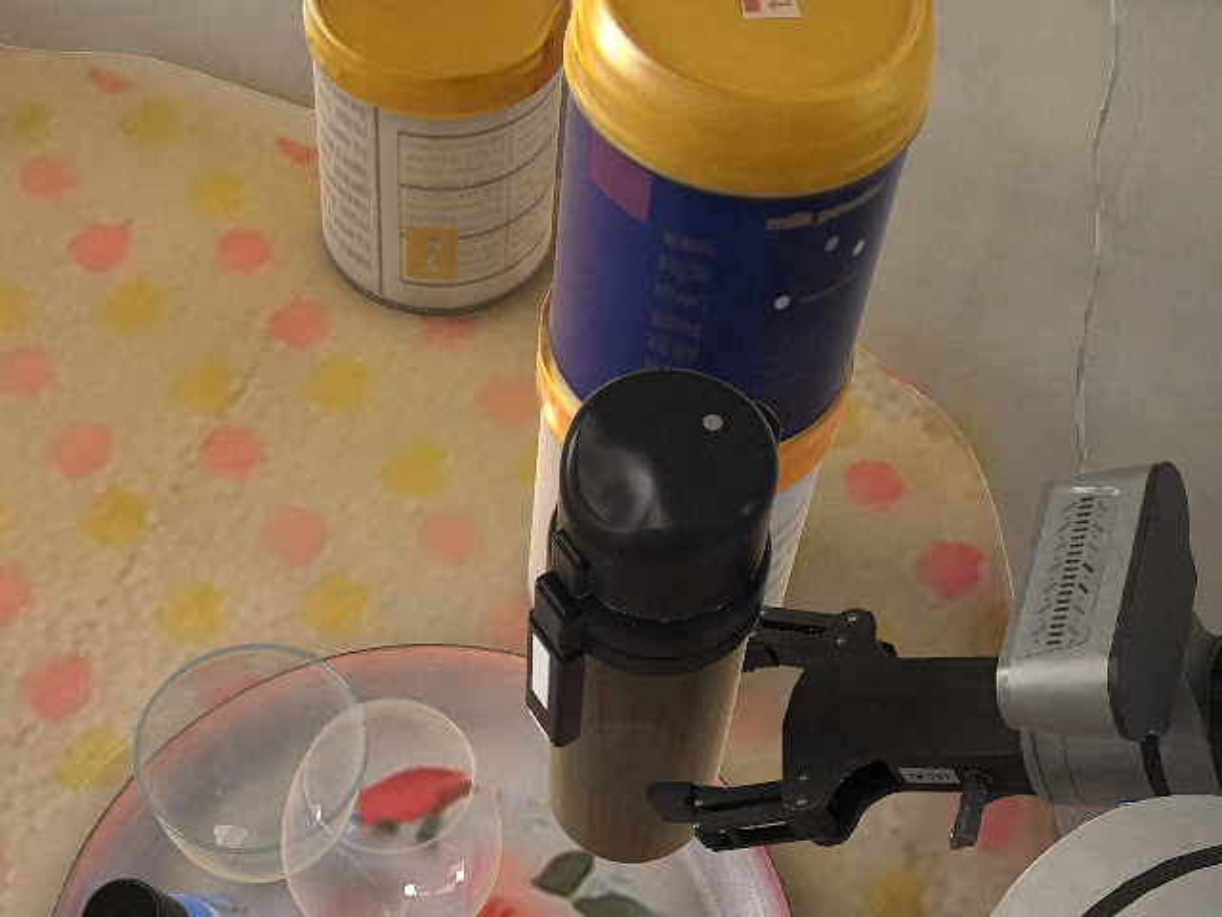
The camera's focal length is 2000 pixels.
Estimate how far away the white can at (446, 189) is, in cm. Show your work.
True size ≈ 12.2 cm
Edge pixels: (321, 186), (553, 192)
Size in pixels = √((553 - 321)² + (192 - 186)²) = 232 px
Distance = focal length × true size / size in pixels = 2000 × 12.2 / 232 = 105.2 cm
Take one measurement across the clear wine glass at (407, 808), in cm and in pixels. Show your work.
True size ≈ 7.7 cm
Edge pixels: (284, 808), (498, 808)
Size in pixels = 498 - 284 = 214 px
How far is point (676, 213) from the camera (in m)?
0.69
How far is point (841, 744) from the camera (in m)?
0.72
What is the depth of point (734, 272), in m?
0.71
